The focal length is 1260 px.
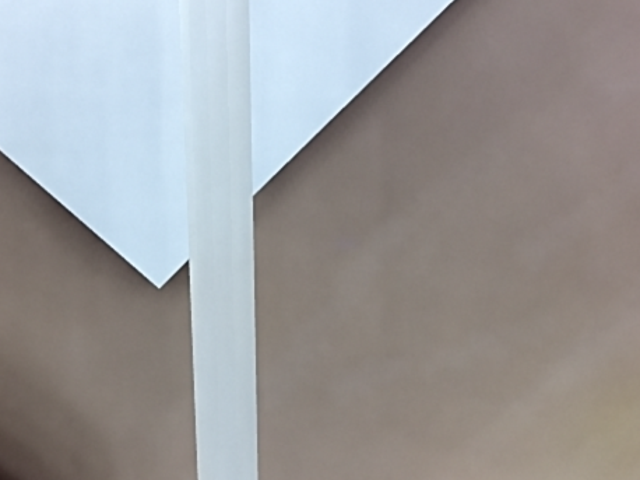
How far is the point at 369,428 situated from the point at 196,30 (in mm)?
240

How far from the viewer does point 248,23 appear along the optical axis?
149 millimetres

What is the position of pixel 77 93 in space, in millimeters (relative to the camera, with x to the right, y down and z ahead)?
(-77, -47, 399)

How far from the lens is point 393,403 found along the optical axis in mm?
459

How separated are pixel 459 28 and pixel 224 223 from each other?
0.22 metres

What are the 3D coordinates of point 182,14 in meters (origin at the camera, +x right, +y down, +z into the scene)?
(-0.033, -0.053, 0.298)

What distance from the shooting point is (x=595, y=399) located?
1.522 feet

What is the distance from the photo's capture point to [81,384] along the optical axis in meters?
0.45

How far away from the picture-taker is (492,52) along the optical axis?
414mm

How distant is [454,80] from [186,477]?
17.4 cm

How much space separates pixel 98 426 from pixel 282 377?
7.0 cm

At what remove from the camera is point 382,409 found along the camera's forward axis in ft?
1.51

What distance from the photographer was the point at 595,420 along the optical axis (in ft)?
1.53

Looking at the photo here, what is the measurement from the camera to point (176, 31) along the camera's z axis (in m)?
0.40

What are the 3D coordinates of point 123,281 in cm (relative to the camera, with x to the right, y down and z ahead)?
(-6.8, 1.5, 43.4)

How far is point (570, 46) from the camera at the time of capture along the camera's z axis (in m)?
0.42
